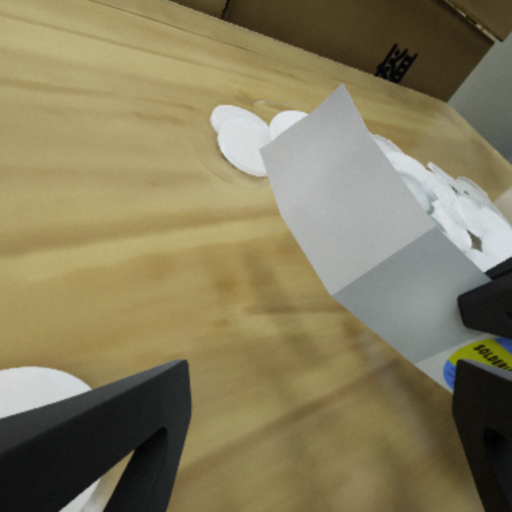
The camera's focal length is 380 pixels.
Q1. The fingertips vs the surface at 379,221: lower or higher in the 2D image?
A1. Lower.

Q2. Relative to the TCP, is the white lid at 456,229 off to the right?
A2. Yep.

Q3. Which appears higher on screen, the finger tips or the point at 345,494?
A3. The finger tips.

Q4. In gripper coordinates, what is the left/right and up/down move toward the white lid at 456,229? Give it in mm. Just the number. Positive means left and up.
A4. (-128, -19)

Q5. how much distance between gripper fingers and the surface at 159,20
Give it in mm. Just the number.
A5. 423

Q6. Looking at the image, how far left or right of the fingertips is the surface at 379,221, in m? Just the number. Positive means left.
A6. -0.023

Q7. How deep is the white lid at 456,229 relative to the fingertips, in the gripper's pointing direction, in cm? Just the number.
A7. 25.1

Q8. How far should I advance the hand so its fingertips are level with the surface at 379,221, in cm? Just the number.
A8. 6.0

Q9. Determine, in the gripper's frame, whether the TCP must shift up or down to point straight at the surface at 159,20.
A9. up

